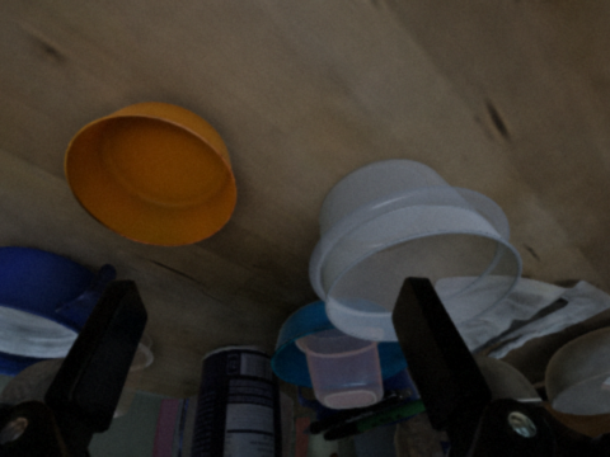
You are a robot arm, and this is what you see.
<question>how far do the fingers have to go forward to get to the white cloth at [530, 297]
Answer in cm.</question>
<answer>8.3 centimeters.</answer>
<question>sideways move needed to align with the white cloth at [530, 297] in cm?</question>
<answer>Right by 20.7 centimeters.</answer>
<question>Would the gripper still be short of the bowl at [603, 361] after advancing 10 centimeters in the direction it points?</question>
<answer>No.</answer>
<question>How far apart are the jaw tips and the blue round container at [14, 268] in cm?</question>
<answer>17.4 centimeters.</answer>
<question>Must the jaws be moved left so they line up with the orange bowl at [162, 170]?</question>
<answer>Yes.</answer>
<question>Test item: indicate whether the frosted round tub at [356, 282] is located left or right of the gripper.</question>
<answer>Right.</answer>
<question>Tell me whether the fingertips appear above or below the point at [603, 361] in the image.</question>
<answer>Above.</answer>
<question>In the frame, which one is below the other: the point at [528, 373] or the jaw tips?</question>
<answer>The point at [528, 373].</answer>
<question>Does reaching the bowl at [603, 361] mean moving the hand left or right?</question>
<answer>Right.</answer>
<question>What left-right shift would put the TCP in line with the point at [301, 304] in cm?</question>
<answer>Right by 2.7 centimeters.</answer>
